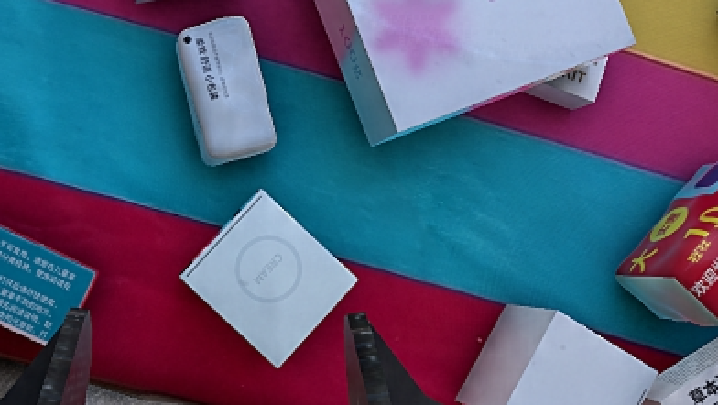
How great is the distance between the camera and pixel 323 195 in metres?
0.322

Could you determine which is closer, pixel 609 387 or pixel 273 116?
pixel 609 387

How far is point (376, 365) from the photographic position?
0.439 ft

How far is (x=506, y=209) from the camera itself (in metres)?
0.339

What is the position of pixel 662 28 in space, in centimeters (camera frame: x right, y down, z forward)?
(11.7, -6.8, 36.0)

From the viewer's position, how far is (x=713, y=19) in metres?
0.366

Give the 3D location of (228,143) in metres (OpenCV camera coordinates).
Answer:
(-0.045, -0.020, 0.294)

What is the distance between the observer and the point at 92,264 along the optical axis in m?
0.301

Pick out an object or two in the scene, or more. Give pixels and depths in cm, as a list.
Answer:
- red wrapped block (676, 259): 31.6 cm
- small white box (299, 279): 28.3 cm

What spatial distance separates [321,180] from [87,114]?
0.090 m

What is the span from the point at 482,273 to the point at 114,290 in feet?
0.450

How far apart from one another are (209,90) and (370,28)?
0.059 meters

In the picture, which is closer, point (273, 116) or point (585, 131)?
point (273, 116)

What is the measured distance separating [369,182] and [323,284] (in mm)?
57

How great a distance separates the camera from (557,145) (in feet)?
1.135

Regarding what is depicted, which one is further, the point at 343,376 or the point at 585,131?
the point at 585,131

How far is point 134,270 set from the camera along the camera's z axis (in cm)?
30.4

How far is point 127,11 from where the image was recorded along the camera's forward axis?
1.018ft
